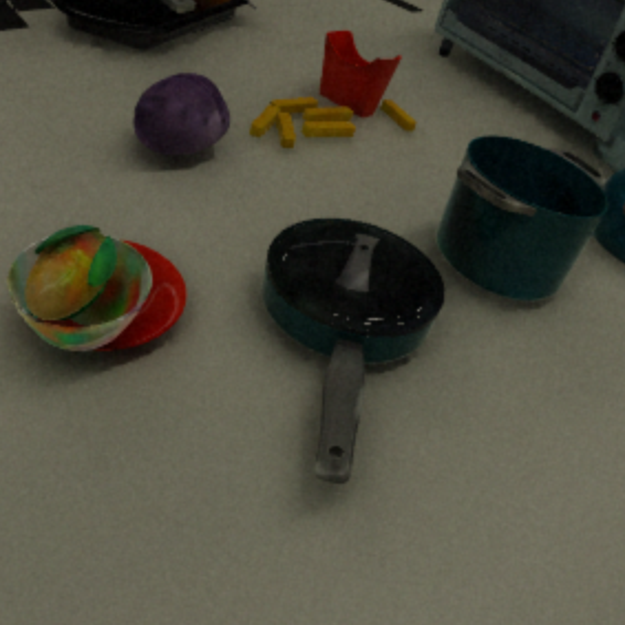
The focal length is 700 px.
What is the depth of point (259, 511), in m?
0.319
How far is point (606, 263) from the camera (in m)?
0.610
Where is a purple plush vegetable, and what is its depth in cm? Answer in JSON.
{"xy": [164, 126], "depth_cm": 48.3}
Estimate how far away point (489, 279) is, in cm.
50.2
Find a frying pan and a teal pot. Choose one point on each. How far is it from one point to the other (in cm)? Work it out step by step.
Frying pan: pixel (341, 425), depth ≈ 33.8 cm
Teal pot: pixel (526, 191), depth ≈ 56.8 cm
Gap in the image plane ≈ 20.4 cm
Depth gap = 56.8 − 33.8 = 23.0 cm
Total distance = √(gap in the image plane² + depth gap²) = √(20.4² + 23.0²) = 30.7 cm
